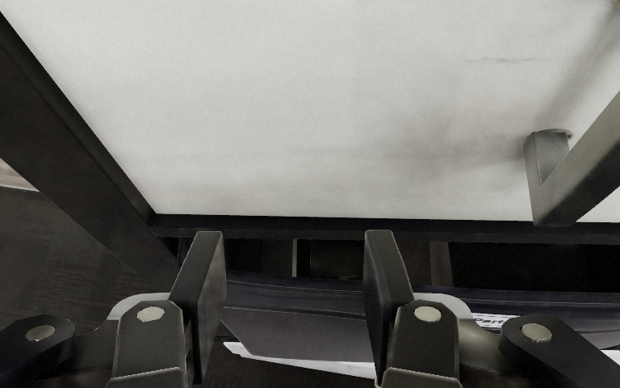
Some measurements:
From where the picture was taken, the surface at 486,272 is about 47 cm away.
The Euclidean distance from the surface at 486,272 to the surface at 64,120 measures 38 cm.
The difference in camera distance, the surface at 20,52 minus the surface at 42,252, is -143 cm.
